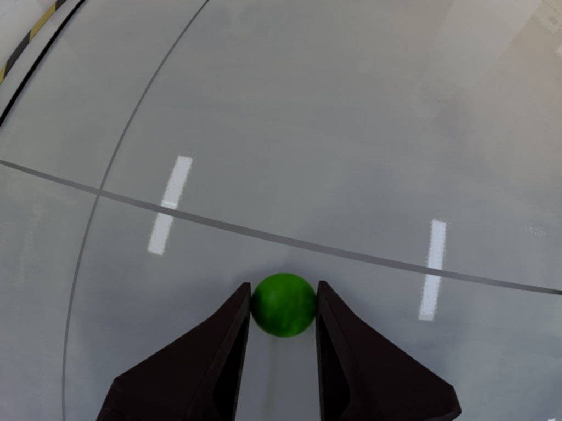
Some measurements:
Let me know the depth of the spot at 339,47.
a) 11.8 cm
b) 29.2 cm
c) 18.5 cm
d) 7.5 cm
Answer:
c) 18.5 cm
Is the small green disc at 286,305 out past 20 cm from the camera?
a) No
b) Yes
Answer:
a) No
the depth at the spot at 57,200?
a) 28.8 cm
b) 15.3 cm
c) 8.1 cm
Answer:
b) 15.3 cm
